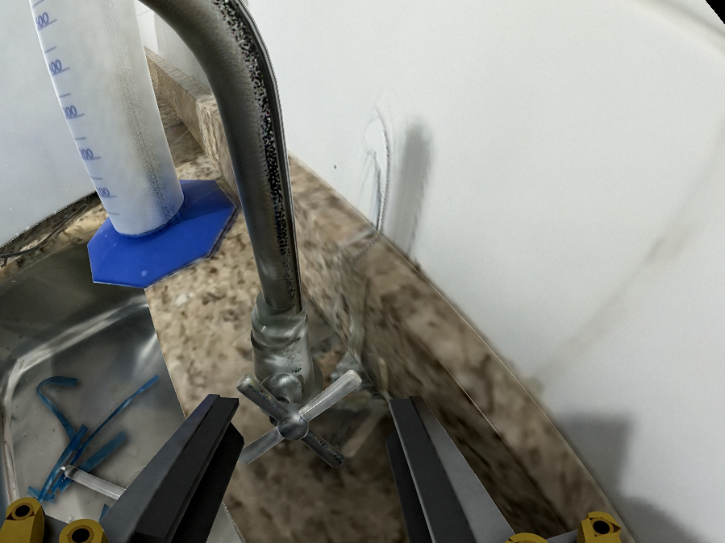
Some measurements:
Suppose you drive the end effector forward by 51 millimeters. Would you still come up short of the graduated cylinder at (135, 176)? (Y/N)

Y

Is the black power cord inside 700 millimeters of the manipulator's finger tips? (Y/N)

Y

Can you tell which is nearer the fingertips, the surface at (68, 395) or the surface at (404, 370)?

The surface at (404, 370) sits closer.

so is the syringe left of the tool tip or what
(Y/N)

Y

Work out how far left or right the graduated cylinder is from the claw.

It comes to 135 millimeters to the left.

The surface at (52, 84) is the target. How far do I shift sideways and vertically to align?

Roughly 250 millimeters to the left and 233 millimeters up.

How much does the wrist need to advance for the fingertips to be even with the syringe?

Approximately 115 millimeters.

How far forward, along the gripper's axis, is the surface at (52, 84) from the tips of the jaws?

115 millimeters from the fingertips.

